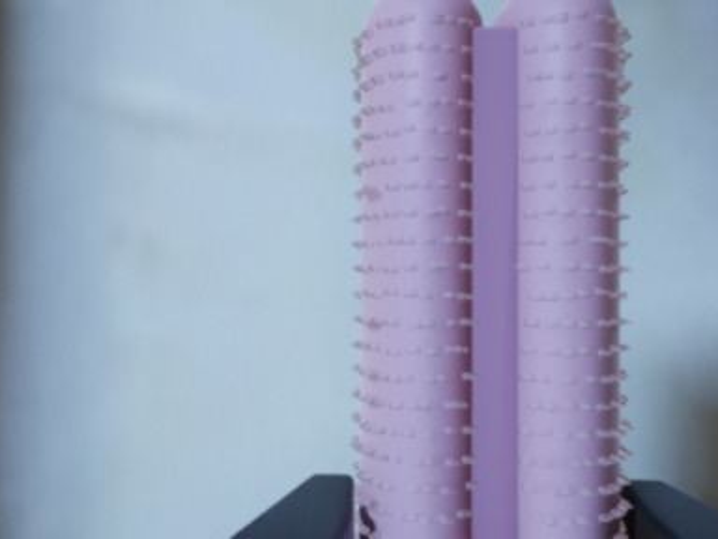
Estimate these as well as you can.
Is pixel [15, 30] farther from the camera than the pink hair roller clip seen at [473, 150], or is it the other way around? pixel [15, 30]
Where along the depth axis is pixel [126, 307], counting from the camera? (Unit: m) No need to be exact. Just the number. 0.16
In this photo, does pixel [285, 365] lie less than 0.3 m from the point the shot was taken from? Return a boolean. True
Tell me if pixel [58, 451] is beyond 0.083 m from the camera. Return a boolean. True
